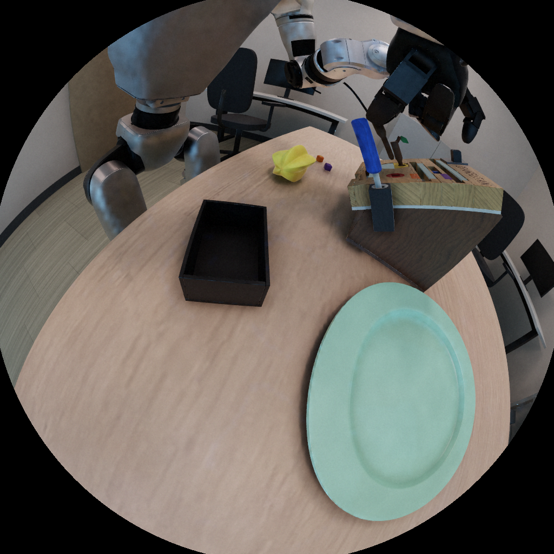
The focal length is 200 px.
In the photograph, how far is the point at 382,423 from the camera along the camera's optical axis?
0.110 metres

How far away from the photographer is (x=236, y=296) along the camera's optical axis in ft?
0.452

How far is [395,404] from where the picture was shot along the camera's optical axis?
4.74 inches

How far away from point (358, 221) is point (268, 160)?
0.226 meters

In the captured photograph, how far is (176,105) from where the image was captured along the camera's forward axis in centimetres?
21.2

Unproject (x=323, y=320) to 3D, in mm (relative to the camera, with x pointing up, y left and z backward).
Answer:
(-36, -40, -161)

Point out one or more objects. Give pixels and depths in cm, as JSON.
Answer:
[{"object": "wooden box", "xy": [435, 201], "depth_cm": 14.3}, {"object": "yellow starfruit", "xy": [294, 167], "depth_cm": 24.7}, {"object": "tub", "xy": [236, 263], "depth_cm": 16.7}, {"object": "plate", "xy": [377, 371], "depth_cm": 13.7}]

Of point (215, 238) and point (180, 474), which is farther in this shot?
point (215, 238)

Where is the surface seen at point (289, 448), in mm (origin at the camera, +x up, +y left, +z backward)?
(-114, -8, -96)

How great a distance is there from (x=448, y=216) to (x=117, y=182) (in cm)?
45.6

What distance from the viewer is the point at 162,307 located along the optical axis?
131 mm

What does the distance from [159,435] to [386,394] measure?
170 mm

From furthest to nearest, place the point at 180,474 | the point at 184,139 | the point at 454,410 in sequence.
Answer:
the point at 184,139, the point at 454,410, the point at 180,474

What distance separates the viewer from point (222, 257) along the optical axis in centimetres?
16.7

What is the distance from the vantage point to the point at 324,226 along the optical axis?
23.9cm

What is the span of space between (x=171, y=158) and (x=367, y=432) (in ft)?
1.662

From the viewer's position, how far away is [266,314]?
15.2cm

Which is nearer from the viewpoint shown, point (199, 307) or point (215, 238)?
point (199, 307)
